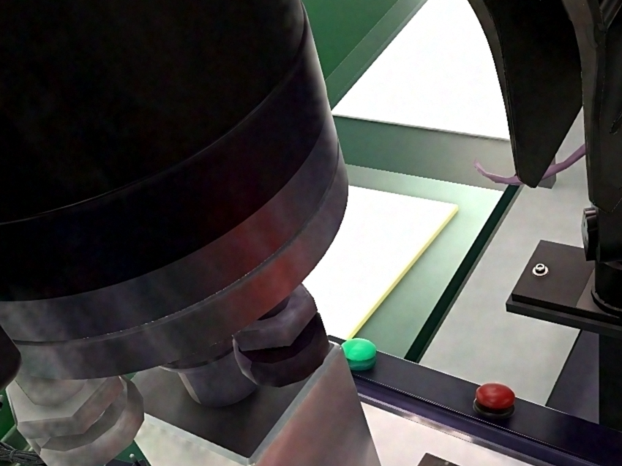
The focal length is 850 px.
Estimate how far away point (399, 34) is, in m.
1.248
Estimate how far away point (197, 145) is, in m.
0.204
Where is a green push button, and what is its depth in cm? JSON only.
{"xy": [361, 347], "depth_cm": 70.3}
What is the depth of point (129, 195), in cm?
20.0
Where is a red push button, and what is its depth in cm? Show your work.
Position in the image: (492, 398)
Edges: (476, 392), (514, 399)
Span in pixels = √((514 - 476)² + (399 - 392)²) = 39 px
Real span ≈ 2.9 cm
Depth = focal length · real span / span in pixels = 850 · 2.9 / 39 = 63.2 cm
